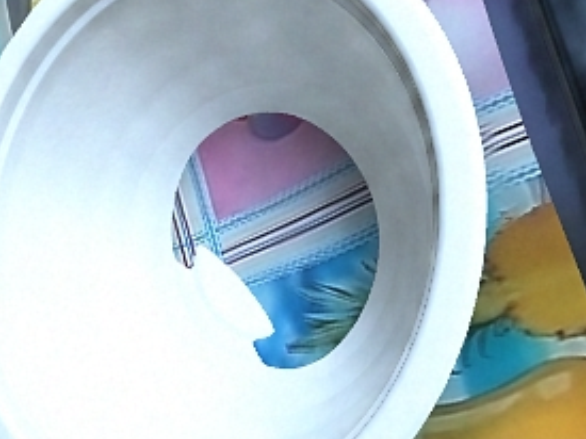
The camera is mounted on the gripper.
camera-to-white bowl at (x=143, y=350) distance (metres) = 0.248
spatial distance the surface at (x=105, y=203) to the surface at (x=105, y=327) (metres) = 0.039
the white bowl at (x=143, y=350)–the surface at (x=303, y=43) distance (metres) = 0.103
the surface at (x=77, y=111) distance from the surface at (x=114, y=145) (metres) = 0.017
